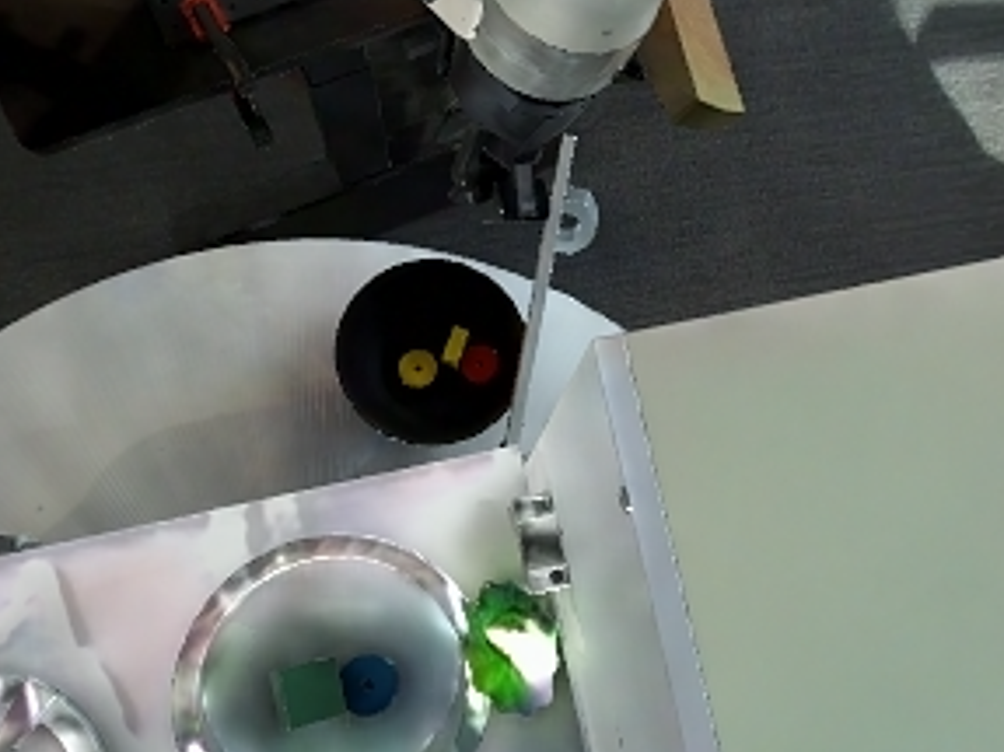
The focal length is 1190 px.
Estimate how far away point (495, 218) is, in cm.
66.0
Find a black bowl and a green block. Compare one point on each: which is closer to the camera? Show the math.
Black bowl: at (372, 320), depth ≈ 111.5 cm
Green block: at (302, 683), depth ≈ 67.1 cm
Depths: 67.1 < 111.5
Closer: green block
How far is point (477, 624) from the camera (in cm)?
64.0
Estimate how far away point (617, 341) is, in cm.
32.3
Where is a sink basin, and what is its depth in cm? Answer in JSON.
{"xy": [376, 603], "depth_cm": 70.7}
